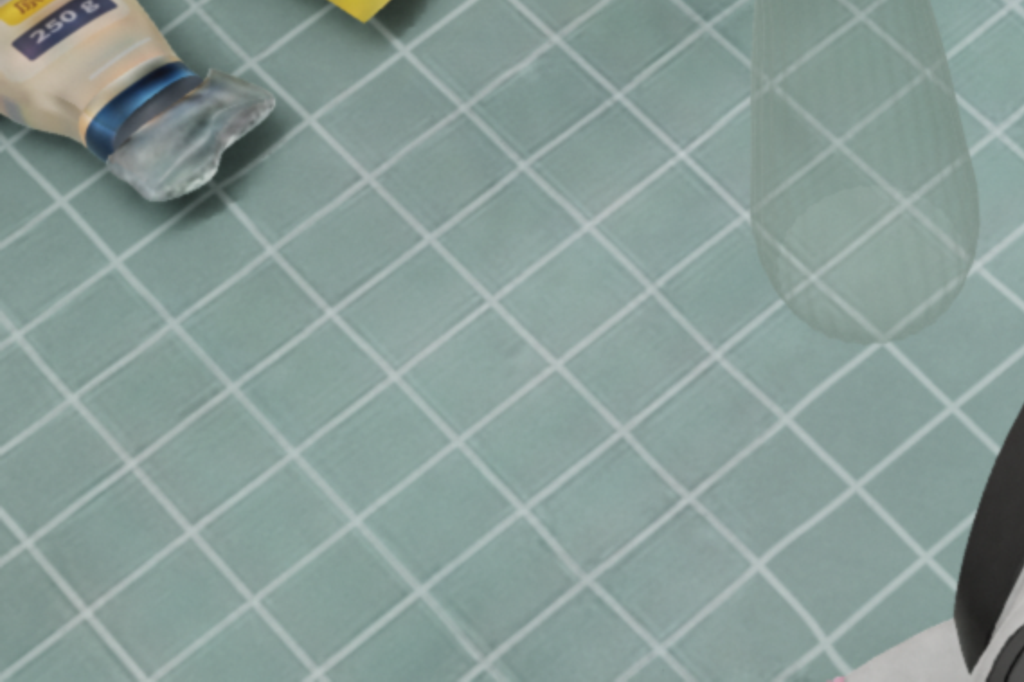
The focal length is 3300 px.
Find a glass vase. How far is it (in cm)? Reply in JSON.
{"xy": [828, 162], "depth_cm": 115.1}
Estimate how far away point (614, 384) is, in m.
1.254
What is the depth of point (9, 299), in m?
1.301
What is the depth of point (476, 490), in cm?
123.5
